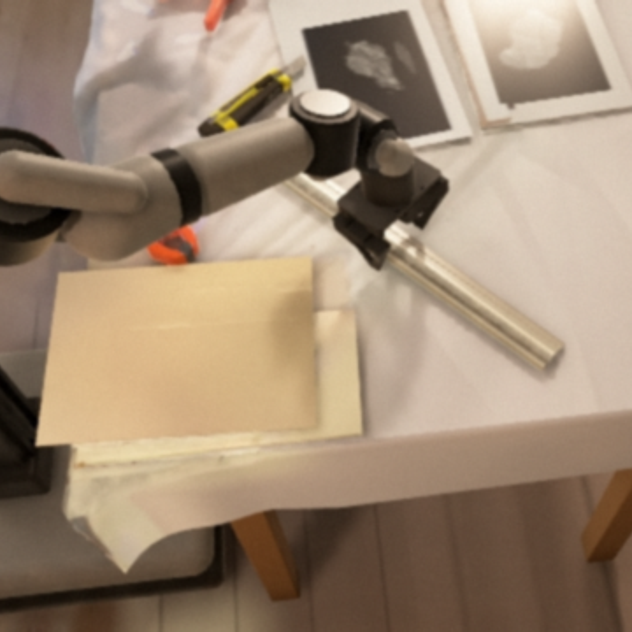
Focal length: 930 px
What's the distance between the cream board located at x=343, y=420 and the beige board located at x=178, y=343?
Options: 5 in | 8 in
8 in

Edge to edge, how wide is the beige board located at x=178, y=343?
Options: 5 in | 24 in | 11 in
11 in

